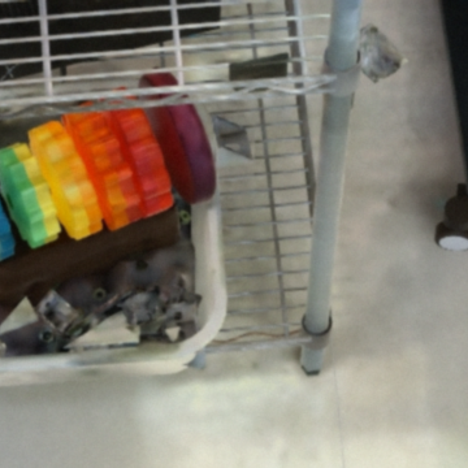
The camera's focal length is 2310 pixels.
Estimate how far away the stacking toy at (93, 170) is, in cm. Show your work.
True span ≈ 21.4 cm
Endpoints: (2, 196), (208, 139)
Apparent span = √((208 − 2)² + (196 − 139)²) = 214 px
Distance = focal length × true span / apparent span = 2310 × 21.4 / 214 = 231.0 cm
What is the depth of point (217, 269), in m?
2.353
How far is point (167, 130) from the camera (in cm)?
233.3
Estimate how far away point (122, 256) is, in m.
2.444
